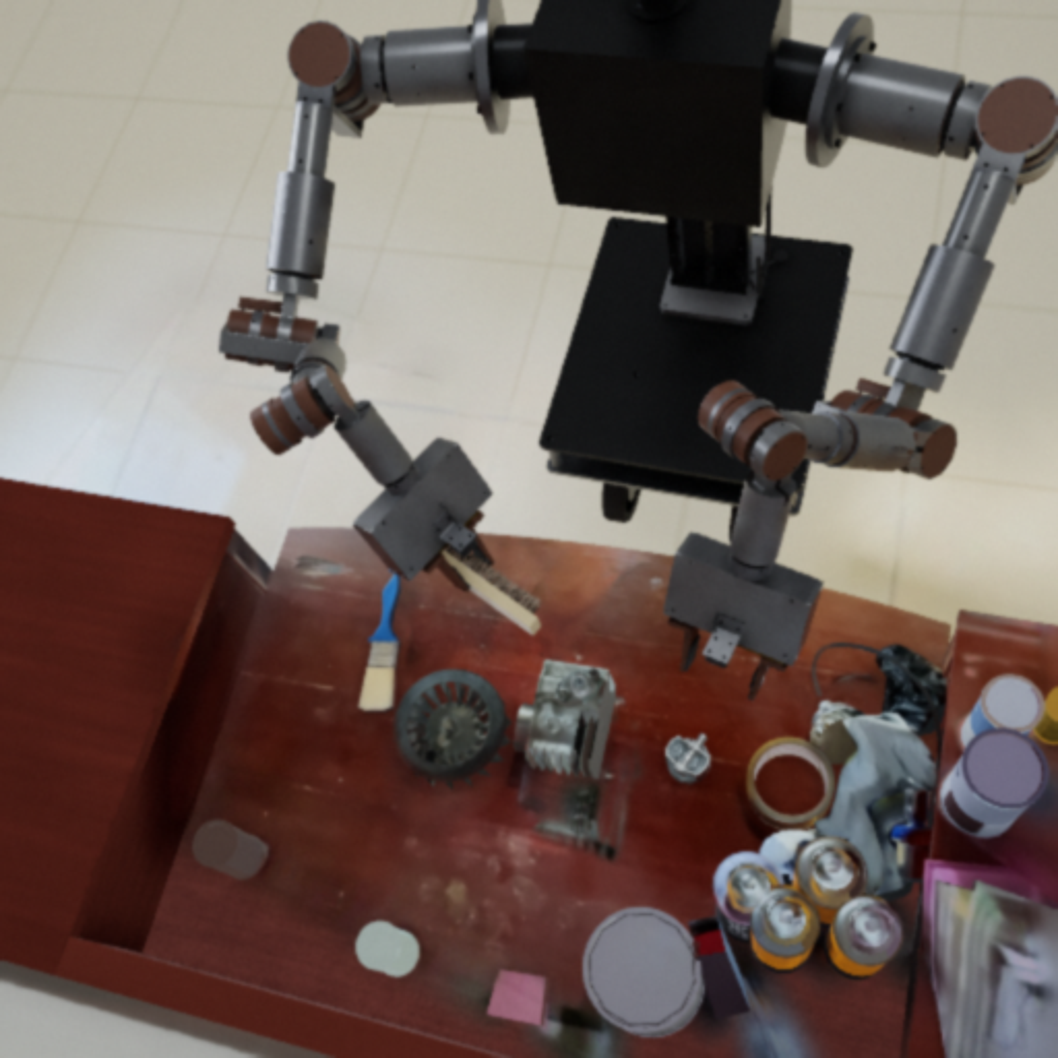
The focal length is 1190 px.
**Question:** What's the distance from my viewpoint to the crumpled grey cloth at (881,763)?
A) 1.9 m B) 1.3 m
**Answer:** B) 1.3 m

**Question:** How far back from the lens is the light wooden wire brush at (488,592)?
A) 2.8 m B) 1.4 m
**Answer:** B) 1.4 m

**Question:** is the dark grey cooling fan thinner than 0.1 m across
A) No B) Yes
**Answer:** A) No

